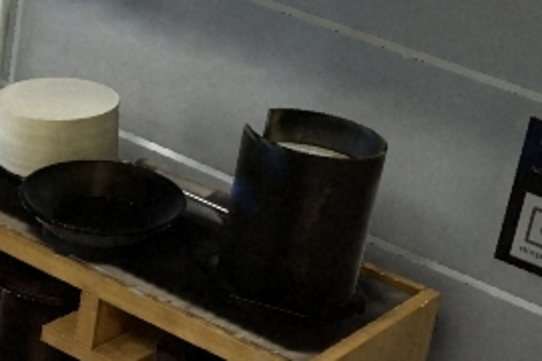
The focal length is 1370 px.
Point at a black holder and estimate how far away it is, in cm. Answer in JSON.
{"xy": [298, 271], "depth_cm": 62.0}
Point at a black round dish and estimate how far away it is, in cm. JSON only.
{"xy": [131, 191], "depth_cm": 69.8}
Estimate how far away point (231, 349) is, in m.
0.607
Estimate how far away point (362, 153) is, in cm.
65.8
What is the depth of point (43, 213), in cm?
65.9
